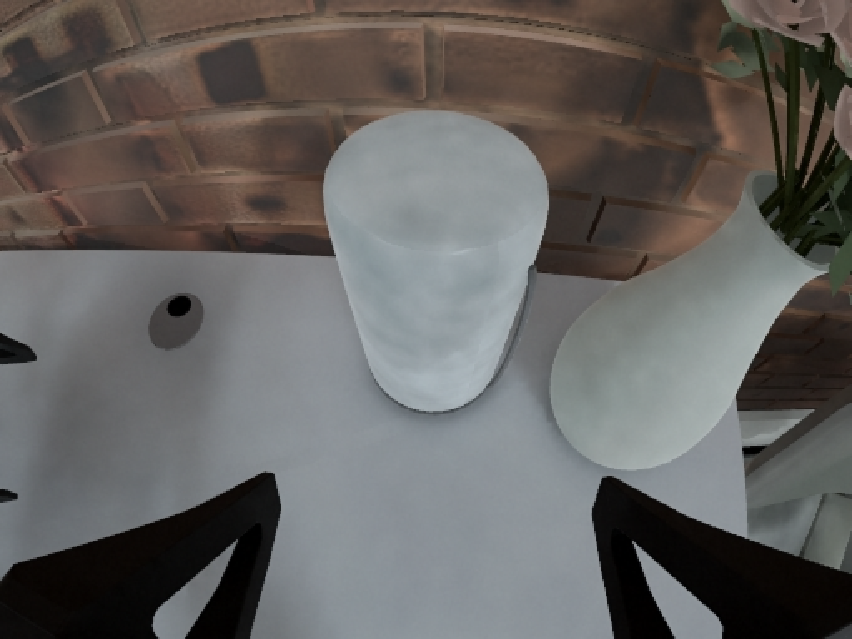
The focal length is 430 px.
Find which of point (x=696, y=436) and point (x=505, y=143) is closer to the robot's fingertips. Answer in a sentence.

Given point (x=696, y=436) and point (x=505, y=143), the closer one to the gripper is point (x=505, y=143).

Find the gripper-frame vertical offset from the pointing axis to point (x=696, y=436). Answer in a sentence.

The up/down move of the end effector in its own frame that lines it up with point (x=696, y=436) is 44 millimetres down.

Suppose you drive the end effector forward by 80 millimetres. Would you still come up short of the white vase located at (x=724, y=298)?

no

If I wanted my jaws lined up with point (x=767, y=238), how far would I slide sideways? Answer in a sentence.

The horizontal offset in the image from the tool tip to point (x=767, y=238) is 113 millimetres to the right.

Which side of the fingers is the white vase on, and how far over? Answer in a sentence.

The horizontal offset in the image from the tool tip to the white vase is 115 millimetres to the right.

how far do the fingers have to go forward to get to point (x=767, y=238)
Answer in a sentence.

The axial distance from the jaws to point (x=767, y=238) is 34 millimetres.

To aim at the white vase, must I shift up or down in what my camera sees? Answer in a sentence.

In image space, the end effector points at the white vase after moving up.

